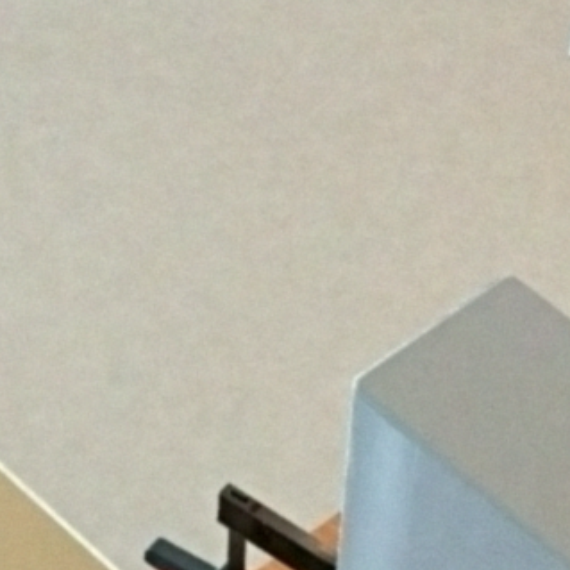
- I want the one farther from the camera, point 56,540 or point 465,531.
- Point 56,540.
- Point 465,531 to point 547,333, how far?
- 0.14 meters.
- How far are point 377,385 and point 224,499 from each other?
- 0.49 meters.
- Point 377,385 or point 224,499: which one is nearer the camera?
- Point 377,385.
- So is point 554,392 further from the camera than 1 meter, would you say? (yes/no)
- Yes.
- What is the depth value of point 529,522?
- 1.79 meters.
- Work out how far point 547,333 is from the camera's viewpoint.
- 1.89 meters.
